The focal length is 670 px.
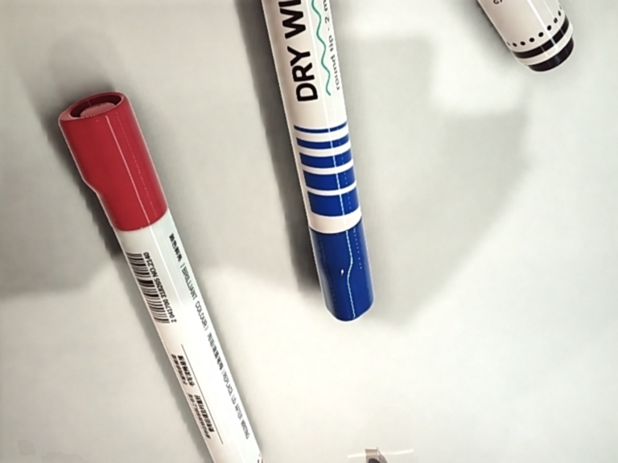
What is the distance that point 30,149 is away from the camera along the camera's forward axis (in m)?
0.163

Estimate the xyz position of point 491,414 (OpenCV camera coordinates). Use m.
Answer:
(0.071, 0.071, 0.258)

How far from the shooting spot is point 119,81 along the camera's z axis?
159 millimetres

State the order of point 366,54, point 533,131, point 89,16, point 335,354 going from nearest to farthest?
point 89,16
point 366,54
point 533,131
point 335,354

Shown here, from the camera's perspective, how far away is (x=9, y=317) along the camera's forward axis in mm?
185

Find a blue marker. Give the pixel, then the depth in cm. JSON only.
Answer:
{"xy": [313, 45], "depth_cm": 15.0}

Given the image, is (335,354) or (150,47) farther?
(335,354)

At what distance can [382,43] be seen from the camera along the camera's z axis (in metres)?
0.170

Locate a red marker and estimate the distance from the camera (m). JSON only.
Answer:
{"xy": [183, 342], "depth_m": 0.184}

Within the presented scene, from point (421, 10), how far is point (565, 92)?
0.174 feet

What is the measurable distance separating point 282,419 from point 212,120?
0.114 meters

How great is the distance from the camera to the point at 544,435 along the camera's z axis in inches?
10.76

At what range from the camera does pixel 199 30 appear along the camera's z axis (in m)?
0.157

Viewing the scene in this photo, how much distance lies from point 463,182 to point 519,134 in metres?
0.021

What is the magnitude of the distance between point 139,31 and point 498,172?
11.0 centimetres

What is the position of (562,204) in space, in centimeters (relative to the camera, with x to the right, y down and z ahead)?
(8.0, -0.9, 21.2)

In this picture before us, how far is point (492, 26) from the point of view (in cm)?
17.5

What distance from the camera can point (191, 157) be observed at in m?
0.173

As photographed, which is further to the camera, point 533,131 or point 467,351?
point 467,351
